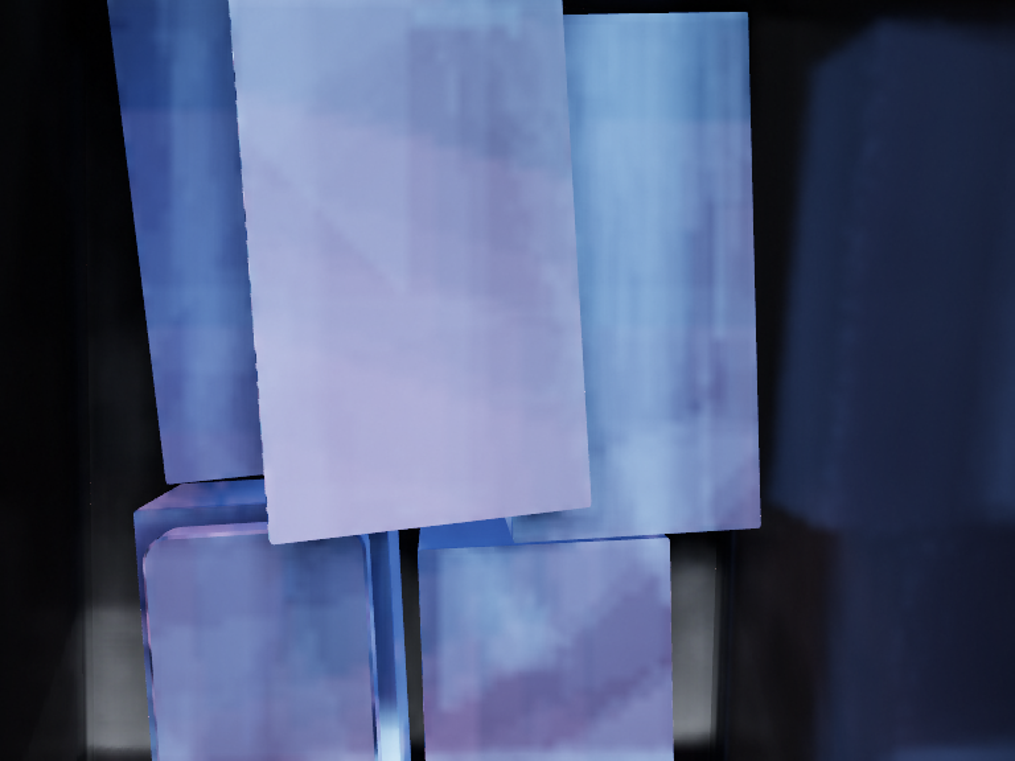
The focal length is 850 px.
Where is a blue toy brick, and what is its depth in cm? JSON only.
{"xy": [428, 134], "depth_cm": 8.0}
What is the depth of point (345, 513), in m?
0.08
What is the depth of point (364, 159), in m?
0.08
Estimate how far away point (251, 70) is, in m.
0.08
